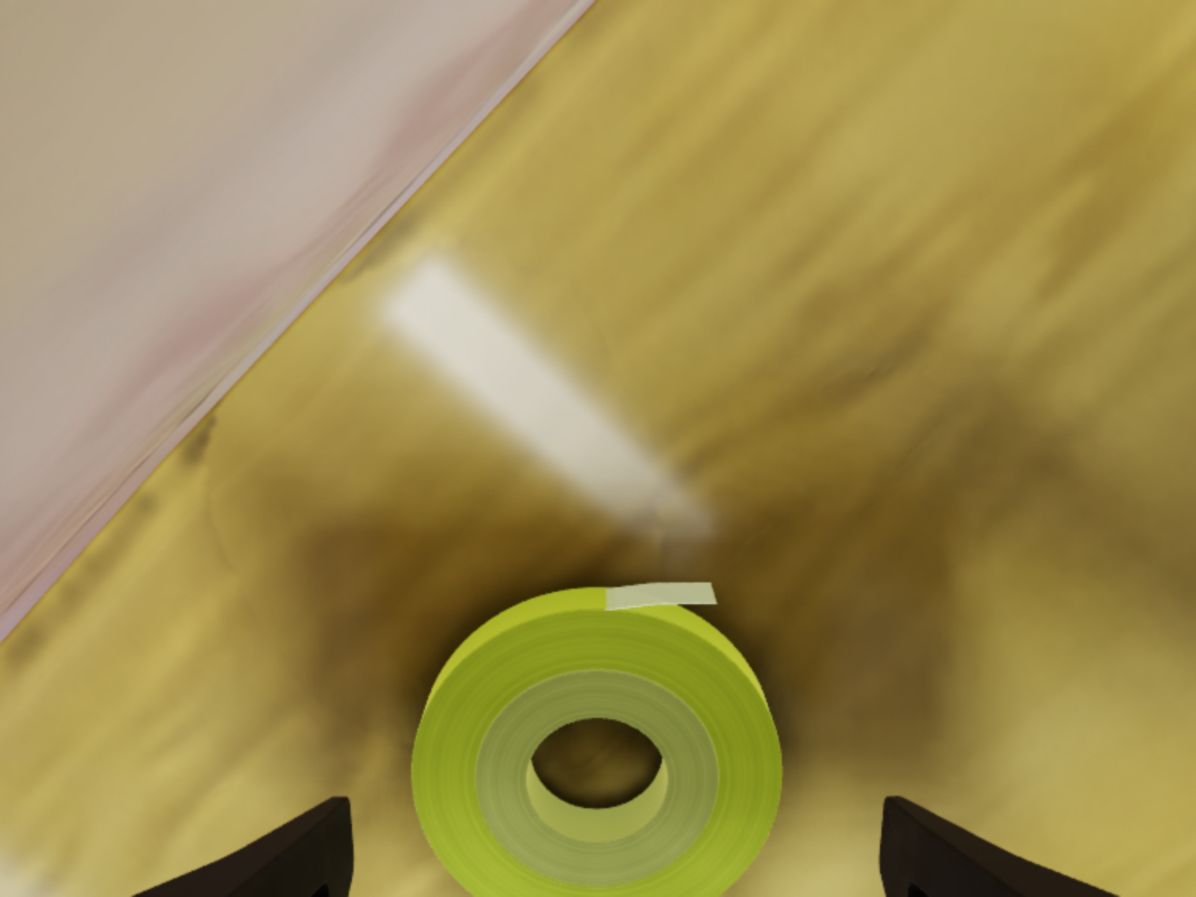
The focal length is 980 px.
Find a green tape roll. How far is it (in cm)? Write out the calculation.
Location: (656, 673)
Opposite edges: (416, 739), (778, 739)
Size in the image = 778 − 416 = 362 px
Real size ≈ 6.6 cm
Distance from the camera = focal length × real size / size in the image = 980 × 6.6 / 362 = 17.9 cm
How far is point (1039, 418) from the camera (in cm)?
17.5
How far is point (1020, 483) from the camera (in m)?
0.18
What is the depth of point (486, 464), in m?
0.18
